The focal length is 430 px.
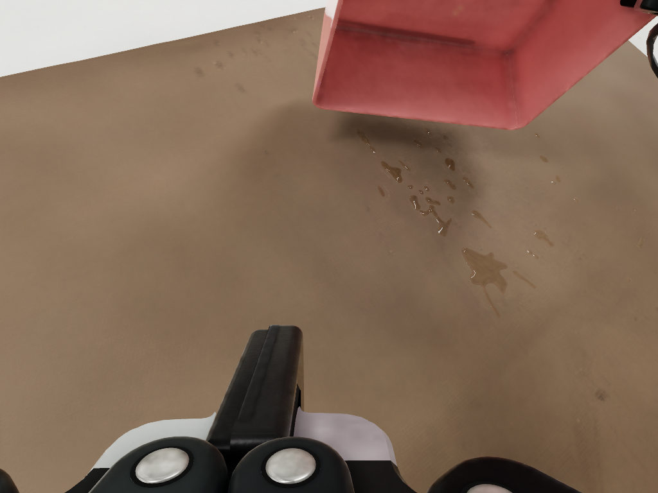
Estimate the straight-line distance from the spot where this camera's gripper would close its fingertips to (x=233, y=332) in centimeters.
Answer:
29.7

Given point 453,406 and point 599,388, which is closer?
point 453,406

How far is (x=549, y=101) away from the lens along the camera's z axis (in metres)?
0.433

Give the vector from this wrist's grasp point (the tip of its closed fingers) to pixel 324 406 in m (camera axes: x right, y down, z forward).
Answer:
(0.006, 0.109, 0.273)

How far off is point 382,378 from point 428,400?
1.85 inches

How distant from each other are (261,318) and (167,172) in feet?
0.585

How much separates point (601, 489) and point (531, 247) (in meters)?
0.245

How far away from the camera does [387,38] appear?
472 millimetres

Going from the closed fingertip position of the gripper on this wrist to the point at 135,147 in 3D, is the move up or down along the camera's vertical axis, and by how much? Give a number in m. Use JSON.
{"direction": "up", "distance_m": 0.127}

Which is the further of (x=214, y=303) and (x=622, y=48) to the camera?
(x=622, y=48)

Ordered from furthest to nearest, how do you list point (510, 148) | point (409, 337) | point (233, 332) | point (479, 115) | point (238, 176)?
1. point (510, 148)
2. point (479, 115)
3. point (238, 176)
4. point (409, 337)
5. point (233, 332)

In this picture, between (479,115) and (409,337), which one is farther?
(479,115)

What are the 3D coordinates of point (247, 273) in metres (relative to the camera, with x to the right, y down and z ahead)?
(-0.077, 0.025, 0.400)

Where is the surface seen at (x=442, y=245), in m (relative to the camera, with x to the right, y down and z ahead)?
(0.124, -0.001, 0.468)

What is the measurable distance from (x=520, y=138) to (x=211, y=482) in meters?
0.631

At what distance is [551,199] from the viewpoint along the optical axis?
1.778ft

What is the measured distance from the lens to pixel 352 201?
0.468 metres

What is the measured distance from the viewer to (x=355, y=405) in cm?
36.7

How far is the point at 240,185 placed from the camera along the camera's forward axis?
1.453ft

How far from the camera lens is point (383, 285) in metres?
0.428

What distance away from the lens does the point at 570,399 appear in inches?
16.46

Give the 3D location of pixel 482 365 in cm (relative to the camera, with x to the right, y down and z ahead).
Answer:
(14.8, 11.5, 41.3)

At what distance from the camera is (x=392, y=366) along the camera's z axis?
39.1 cm

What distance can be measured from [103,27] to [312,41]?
0.255 metres

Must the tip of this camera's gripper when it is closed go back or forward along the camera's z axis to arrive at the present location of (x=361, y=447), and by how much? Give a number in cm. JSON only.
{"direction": "back", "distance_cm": 3.6}

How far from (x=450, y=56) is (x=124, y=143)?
0.364 meters

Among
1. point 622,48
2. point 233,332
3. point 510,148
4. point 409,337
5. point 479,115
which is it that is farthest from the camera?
point 622,48
